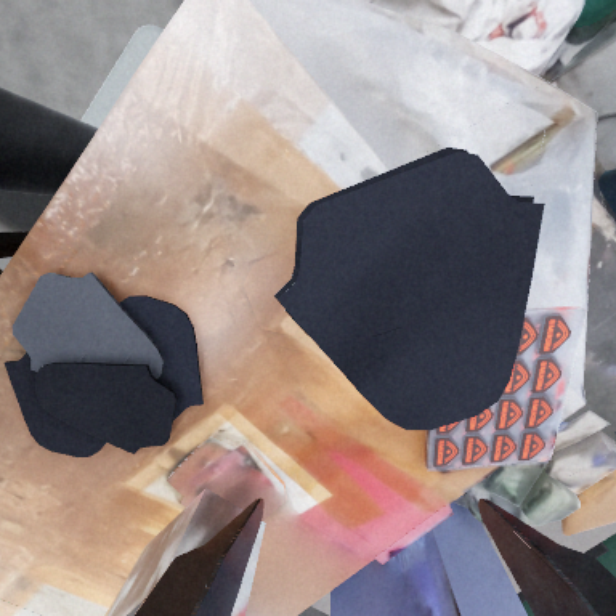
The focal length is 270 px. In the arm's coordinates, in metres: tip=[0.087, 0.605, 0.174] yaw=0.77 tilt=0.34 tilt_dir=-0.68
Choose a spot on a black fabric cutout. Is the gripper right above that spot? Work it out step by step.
Black fabric cutout: at (40, 430)
Spot straight below the gripper: (347, 341)
Offset right in the image ≈ -0.302 m
Offset up in the image ≈ -0.087 m
Image right, in the arm's axes = (cos(yaw), sin(yaw)) = (cos(0.77), sin(0.77)) = (0.718, 0.696)
Image up, in the arm's axes = (-sin(yaw), cos(yaw)) = (-0.696, 0.718)
Move = offset right × image right + offset up × image up = -0.302 × (0.718, 0.696) + (-0.087) × (-0.696, 0.718) = (-0.156, -0.273) m
Target = tip + move = (0.087, 0.605) + (-0.156, -0.273) = (-0.069, 0.332) m
Distance to move = √((-0.156)² + (-0.273)²) = 0.314 m
Lined up (within 0.02 m)? 0.314 ≥ 0.02, so no
